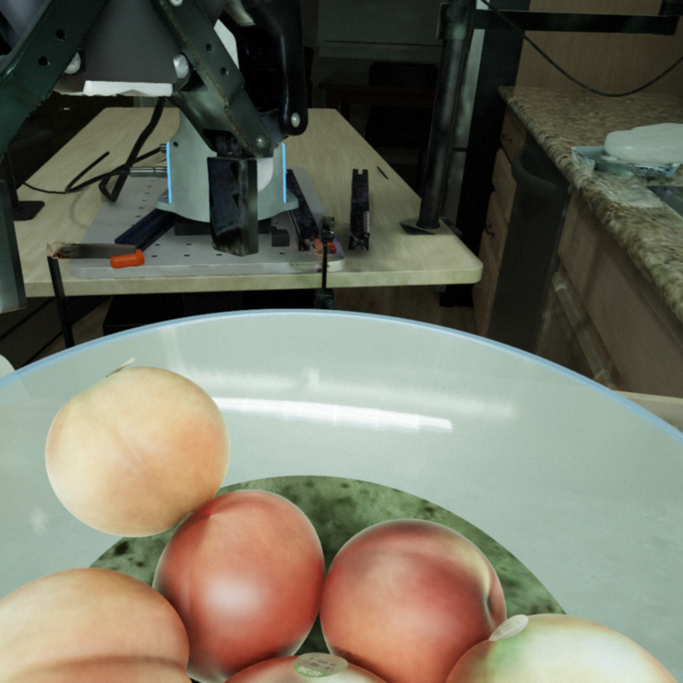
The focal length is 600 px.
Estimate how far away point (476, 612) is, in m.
0.192
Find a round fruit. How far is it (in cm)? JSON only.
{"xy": [169, 456], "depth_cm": 20.8}
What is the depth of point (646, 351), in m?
0.716
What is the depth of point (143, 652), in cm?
15.8
